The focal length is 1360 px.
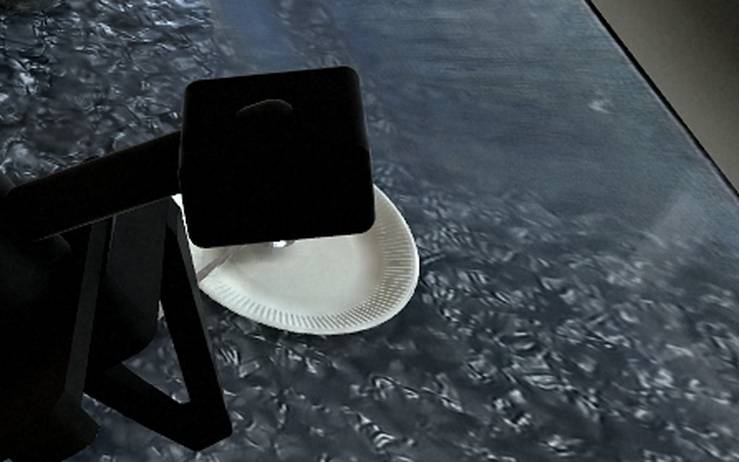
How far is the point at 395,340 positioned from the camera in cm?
92.2

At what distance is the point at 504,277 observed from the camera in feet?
3.283

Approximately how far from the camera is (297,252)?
37.30 inches

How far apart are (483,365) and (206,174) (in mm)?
663

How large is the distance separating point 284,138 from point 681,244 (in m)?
0.845

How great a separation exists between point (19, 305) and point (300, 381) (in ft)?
1.872

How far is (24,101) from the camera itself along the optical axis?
968 mm

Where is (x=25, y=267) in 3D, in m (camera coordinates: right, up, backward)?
(-0.079, -0.008, -0.309)

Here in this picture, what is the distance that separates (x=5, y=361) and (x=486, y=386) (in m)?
0.638

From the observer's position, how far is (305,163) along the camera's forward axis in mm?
288

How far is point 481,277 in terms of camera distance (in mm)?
993

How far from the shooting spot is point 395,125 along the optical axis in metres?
1.085

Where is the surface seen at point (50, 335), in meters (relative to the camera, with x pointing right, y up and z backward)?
(-0.073, -0.024, -0.306)

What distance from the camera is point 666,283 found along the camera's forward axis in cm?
105.4

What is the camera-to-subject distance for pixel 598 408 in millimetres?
939

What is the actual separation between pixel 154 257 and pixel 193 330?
0.042 metres

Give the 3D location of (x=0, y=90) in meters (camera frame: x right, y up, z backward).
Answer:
(-0.268, 0.102, -0.968)
